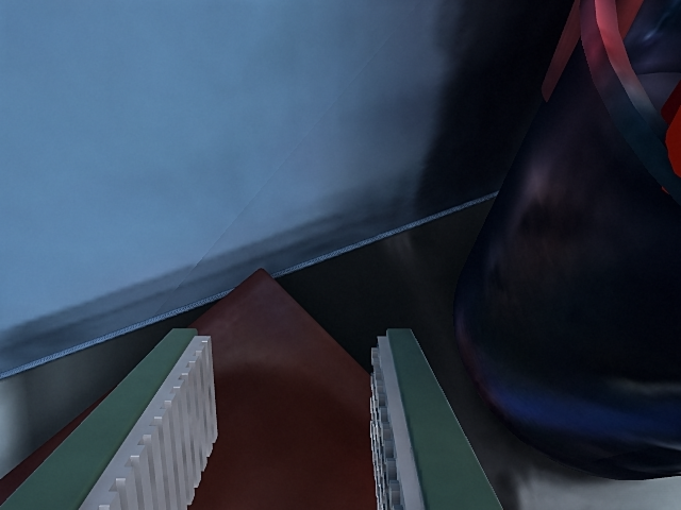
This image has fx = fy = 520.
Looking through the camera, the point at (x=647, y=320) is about seven centimetres away.
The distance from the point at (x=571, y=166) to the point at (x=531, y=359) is four centimetres.
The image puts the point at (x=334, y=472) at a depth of eleven centimetres.
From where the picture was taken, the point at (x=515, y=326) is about ten centimetres away.
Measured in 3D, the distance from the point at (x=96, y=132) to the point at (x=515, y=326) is eight centimetres.
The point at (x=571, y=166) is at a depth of seven centimetres.
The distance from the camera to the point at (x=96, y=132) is nine centimetres.
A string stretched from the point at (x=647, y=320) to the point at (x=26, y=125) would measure nine centimetres.
